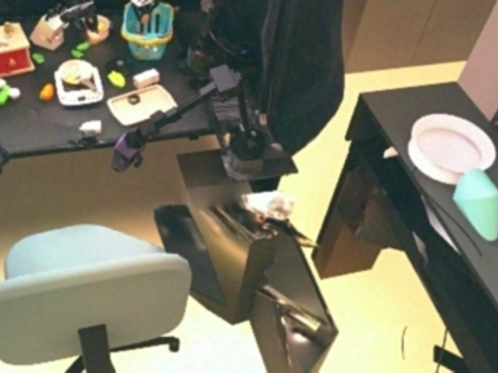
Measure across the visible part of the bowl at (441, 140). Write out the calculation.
Real span ~ 22.8 cm
Edge pixels: (412, 130), (487, 168)
Apparent span = sqrt((487 - 412)**2 + (168 - 130)**2) = 84 px
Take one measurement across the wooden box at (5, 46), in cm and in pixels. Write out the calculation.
Real span ~ 18.4 cm
Edge pixels: (1, 26), (11, 75)
Apparent span = sqrt((11 - 1)**2 + (75 - 26)**2) = 50 px
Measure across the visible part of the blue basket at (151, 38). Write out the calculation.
Real span ~ 18.5 cm
Edge pixels: (122, 28), (172, 32)
Apparent span = sqrt((172 - 122)**2 + (32 - 28)**2) = 50 px
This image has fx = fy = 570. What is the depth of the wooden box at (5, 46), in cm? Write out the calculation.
Depth = focal length * real span / apparent span = 570 * 18.4 / 50 = 209.8 cm
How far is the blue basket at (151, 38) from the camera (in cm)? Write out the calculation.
Depth = focal length * real span / apparent span = 570 * 18.5 / 50 = 210.9 cm
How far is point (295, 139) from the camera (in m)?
1.939
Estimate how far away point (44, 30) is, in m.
2.144
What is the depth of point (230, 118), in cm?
204.6
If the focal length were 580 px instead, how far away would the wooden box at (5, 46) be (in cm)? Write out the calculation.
Depth = focal length * real span / apparent span = 580 * 18.4 / 50 = 213.4 cm
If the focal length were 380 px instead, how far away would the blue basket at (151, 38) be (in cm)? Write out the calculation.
Depth = focal length * real span / apparent span = 380 * 18.5 / 50 = 140.6 cm
